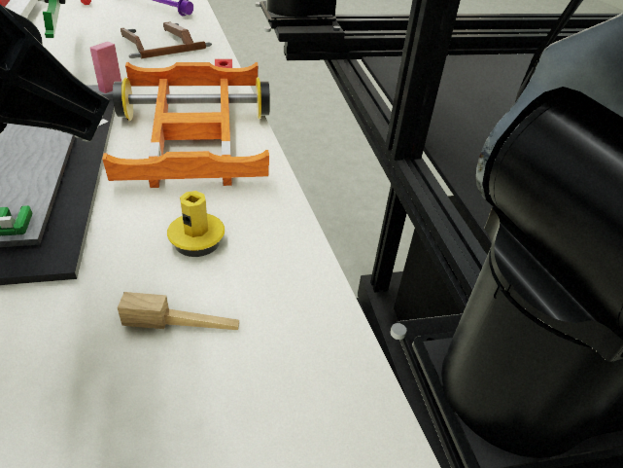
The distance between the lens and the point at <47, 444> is 265 millimetres.
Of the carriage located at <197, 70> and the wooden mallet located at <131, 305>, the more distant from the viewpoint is the carriage.
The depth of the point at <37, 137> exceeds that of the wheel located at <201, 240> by 90 millimetres.
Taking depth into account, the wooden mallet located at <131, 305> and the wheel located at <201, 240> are 77 millimetres apart.
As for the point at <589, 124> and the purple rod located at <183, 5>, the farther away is the purple rod located at <183, 5>.
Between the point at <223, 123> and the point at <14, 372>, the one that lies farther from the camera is the point at <223, 123>.
